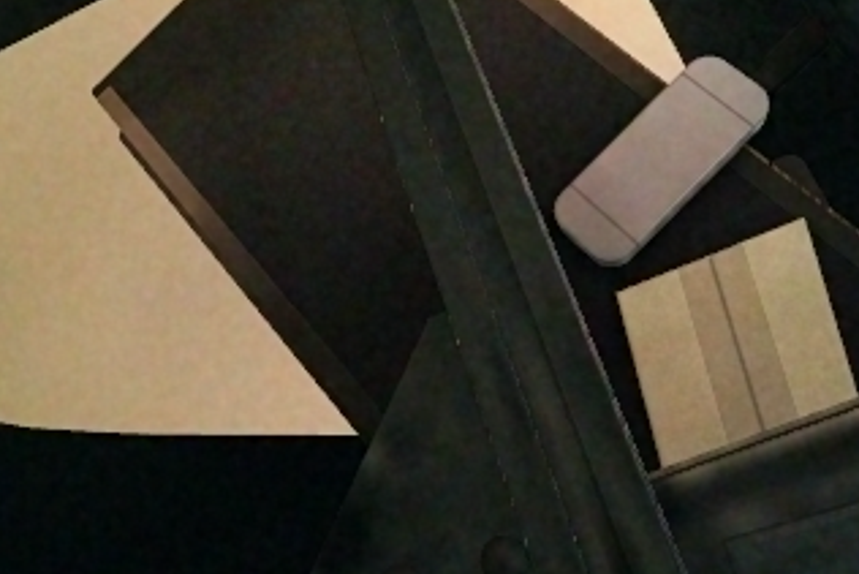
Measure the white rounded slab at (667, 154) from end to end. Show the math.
True span ≈ 10.0 cm
Endpoints: (577, 244), (746, 76)
Apparent span = √((746 − 577)² + (244 − 76)²) = 238 px
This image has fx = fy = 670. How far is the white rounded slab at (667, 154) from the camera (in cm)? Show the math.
Depth = focal length × true span / apparent span = 670 × 10.0 / 238 = 28.2 cm
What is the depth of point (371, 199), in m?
0.322
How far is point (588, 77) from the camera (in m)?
0.312
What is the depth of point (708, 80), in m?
0.285
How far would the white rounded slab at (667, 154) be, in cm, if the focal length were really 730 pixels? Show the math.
Depth = focal length × true span / apparent span = 730 × 10.0 / 238 = 30.7 cm
